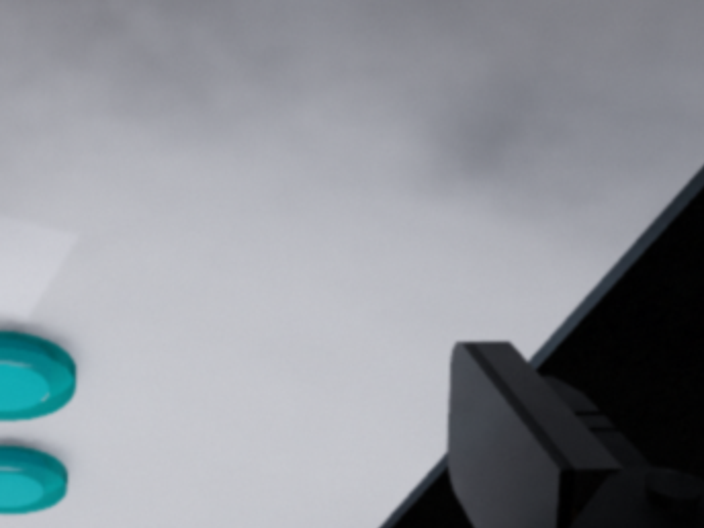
Is the spot at <381, 70> at a shallower depth than the spot at <475, 312>? Reply YES or NO.
=> YES
How far is the teal token at <21, 469> from where the picture was taken?
=> ~226 mm
What distance separates the spot at <41, 393> from the camera?
=> ~201 mm
